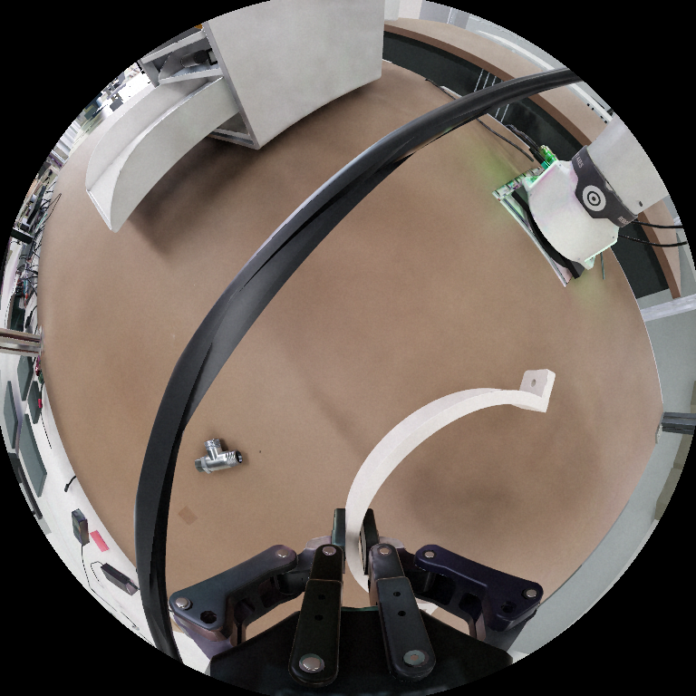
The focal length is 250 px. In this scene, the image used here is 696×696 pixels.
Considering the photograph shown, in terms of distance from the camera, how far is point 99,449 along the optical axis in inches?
9.33

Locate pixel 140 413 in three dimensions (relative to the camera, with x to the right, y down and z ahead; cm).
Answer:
(-28.8, 9.1, 24.6)

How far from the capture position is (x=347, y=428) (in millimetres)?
248

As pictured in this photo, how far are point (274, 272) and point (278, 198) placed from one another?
1.076ft

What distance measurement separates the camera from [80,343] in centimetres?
25.5

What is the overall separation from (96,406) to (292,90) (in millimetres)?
586

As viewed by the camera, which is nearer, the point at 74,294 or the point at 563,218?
the point at 563,218

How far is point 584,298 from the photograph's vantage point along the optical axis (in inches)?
10.51

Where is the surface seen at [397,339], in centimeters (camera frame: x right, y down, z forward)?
(5.3, -0.9, 25.8)

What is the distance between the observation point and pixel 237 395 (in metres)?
0.25

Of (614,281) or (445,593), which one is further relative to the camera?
(614,281)

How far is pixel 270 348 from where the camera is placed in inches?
10.09

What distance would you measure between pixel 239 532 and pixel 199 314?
0.929 ft

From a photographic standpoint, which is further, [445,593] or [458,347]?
[458,347]

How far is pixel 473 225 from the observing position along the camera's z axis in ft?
0.90

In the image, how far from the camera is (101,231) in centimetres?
27.9

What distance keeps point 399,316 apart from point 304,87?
39.2cm
